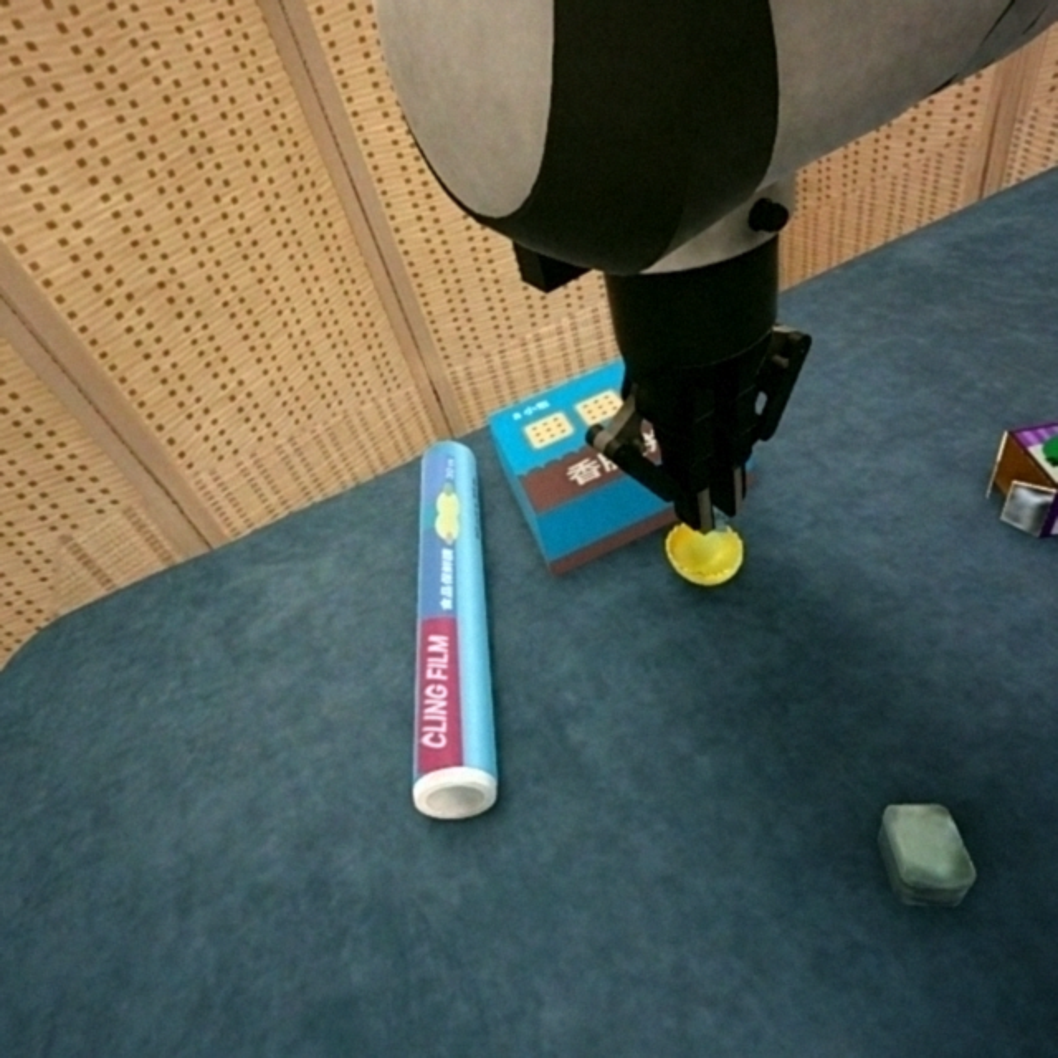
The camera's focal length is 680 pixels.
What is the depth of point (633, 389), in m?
0.324
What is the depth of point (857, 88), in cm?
13.2
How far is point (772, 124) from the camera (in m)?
0.123
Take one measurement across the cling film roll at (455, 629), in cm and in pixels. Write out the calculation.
Real size: about 4.4 cm
Edge pixels: (416, 629), (487, 629)
Size in pixels = 487 - 416 = 71 px
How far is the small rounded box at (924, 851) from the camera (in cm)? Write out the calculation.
Real size: about 4.2 cm
Edge pixels: (909, 805), (942, 905)
Size in pixels = sqrt((942 - 909)^2 + (905 - 805)^2) = 105 px
Depth = focal length * real size / size in pixels = 680 * 4.2 / 105 = 27.2 cm
